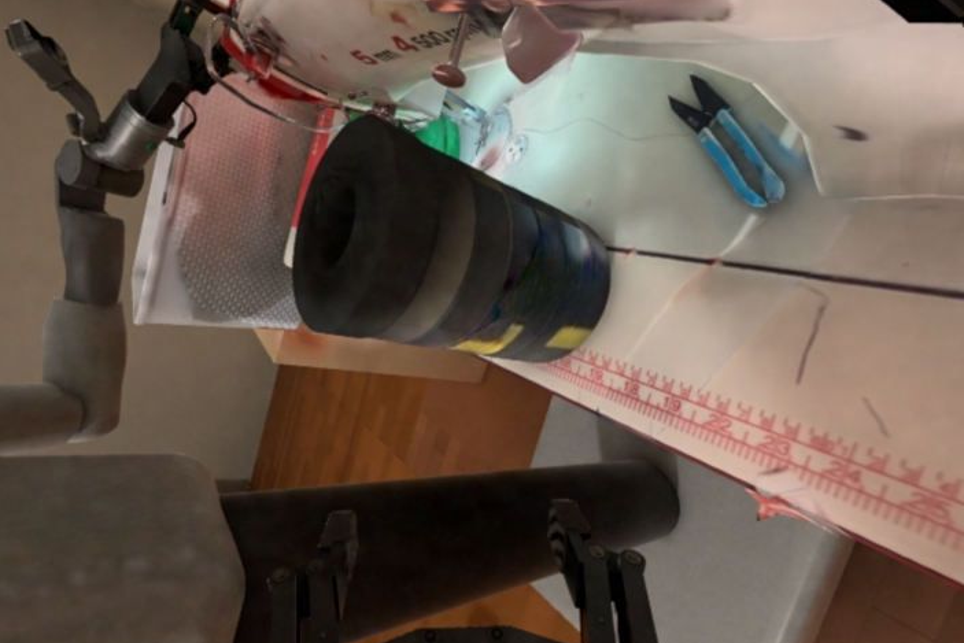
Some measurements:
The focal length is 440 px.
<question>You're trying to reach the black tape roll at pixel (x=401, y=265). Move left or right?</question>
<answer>left</answer>
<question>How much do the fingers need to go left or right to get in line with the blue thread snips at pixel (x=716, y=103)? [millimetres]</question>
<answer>159 mm right</answer>
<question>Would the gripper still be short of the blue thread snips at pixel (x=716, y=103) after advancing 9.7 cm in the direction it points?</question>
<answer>yes</answer>
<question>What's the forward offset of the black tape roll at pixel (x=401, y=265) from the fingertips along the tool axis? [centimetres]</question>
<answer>5.4 cm</answer>
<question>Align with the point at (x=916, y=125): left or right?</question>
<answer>right</answer>
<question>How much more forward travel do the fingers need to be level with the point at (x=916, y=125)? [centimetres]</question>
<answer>1.6 cm</answer>
